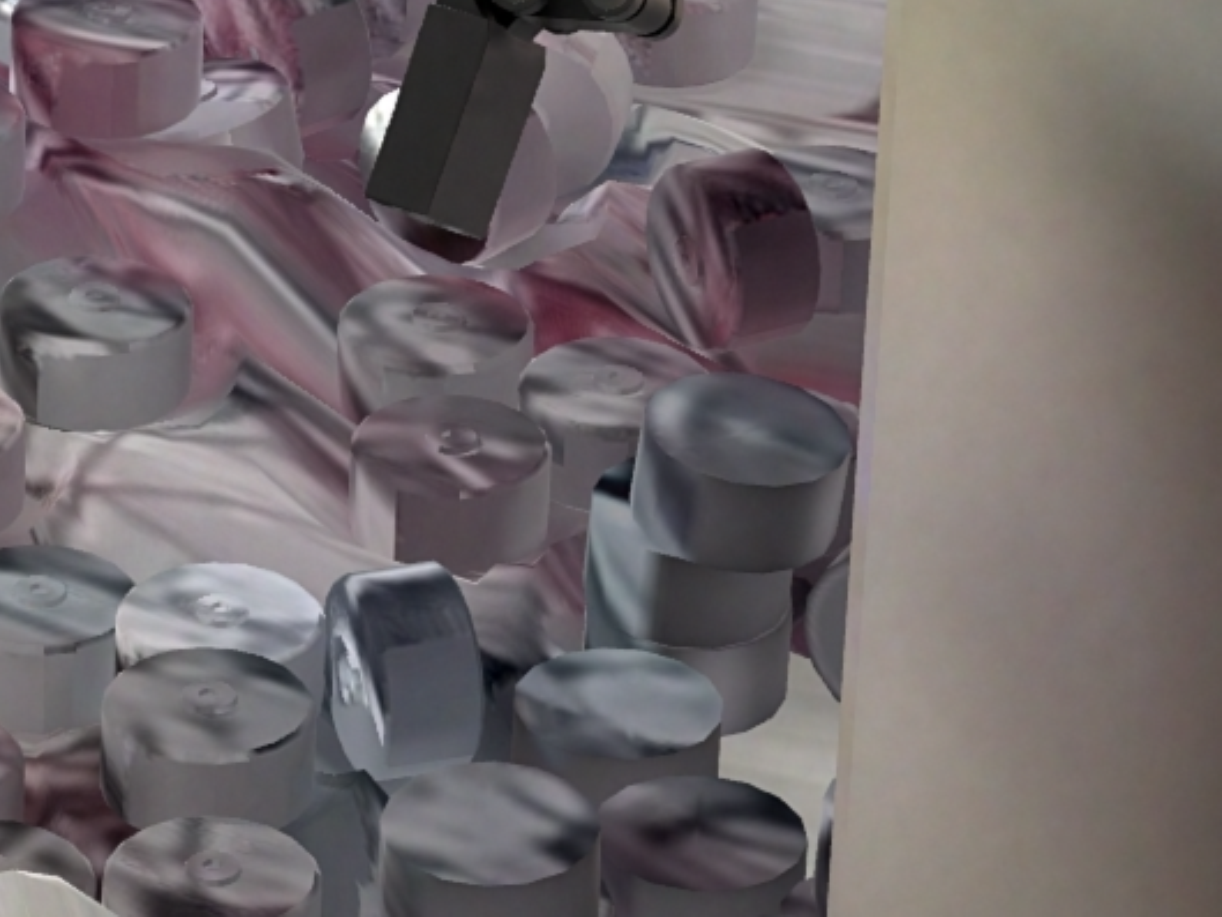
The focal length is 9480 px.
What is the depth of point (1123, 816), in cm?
83.3
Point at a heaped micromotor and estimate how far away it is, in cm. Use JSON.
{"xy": [786, 474], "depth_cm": 108.3}
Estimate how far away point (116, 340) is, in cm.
114.5
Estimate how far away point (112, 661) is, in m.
1.097
